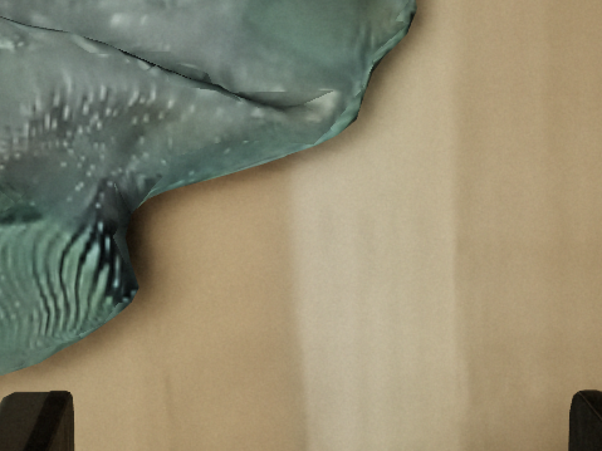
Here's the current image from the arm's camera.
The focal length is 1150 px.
Seen from the camera, the surface at 391,328 lies at a depth of 187 millimeters.
Seen from the camera, the surface at 28,416 lies at a depth of 95 millimeters.
Seen from the camera, the surface at 165,402 lies at a depth of 194 millimeters.
Seen from the camera, the surface at 572,304 lies at a depth of 183 millimeters.
Seen from the camera, the surface at 68,28 lies at a depth of 178 millimeters.
Seen from the camera, the surface at 512,450 lies at a depth of 188 millimeters.
The camera sees the surface at 113,214 at a depth of 180 millimeters.
